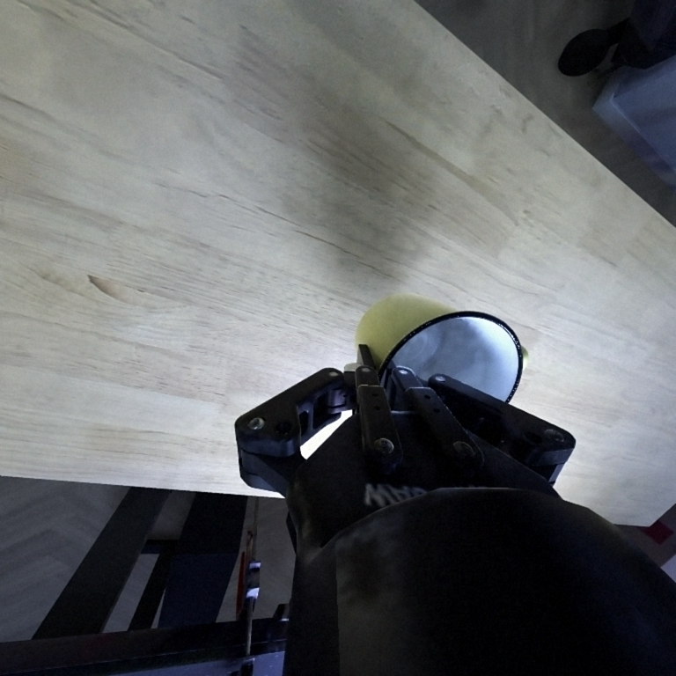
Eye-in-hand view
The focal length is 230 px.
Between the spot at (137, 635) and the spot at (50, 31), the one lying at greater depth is the spot at (137, 635).
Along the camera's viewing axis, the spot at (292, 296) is 230 mm out.
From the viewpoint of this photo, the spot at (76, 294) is 196 mm away.
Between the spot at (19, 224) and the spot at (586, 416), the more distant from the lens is the spot at (586, 416).
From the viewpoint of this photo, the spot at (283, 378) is 262 mm away.
